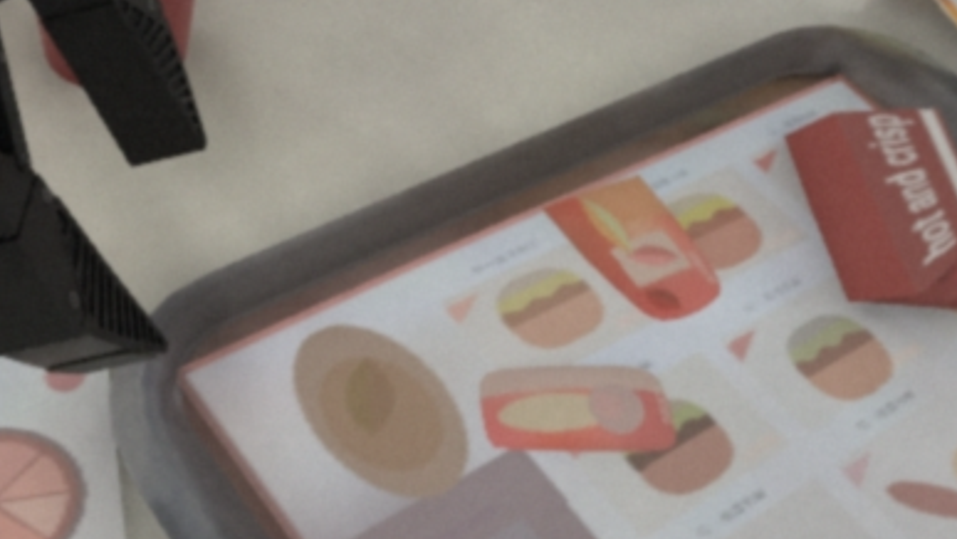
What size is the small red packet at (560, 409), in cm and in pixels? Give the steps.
Real size ≈ 7.2 cm
Endpoints: (482, 409), (670, 409)
Apparent size = 670 − 482 = 188 px
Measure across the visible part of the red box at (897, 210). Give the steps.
Real size ≈ 9.3 cm
Endpoints: (857, 111), (938, 309)
Apparent size = √((938 − 857)² + (309 − 111)²) = 214 px
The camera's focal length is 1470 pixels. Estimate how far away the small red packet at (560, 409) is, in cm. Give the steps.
Depth = focal length × real size / apparent size = 1470 × 7.2 / 188 = 56.3 cm
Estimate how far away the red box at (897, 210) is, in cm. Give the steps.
Depth = focal length × real size / apparent size = 1470 × 9.3 / 214 = 63.9 cm
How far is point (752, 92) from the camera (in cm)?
71.1
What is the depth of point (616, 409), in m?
0.548
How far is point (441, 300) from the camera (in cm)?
57.7
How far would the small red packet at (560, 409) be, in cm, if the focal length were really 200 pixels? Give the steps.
Depth = focal length × real size / apparent size = 200 × 7.2 / 188 = 7.7 cm
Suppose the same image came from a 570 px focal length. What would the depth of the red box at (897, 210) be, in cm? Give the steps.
Depth = focal length × real size / apparent size = 570 × 9.3 / 214 = 24.8 cm
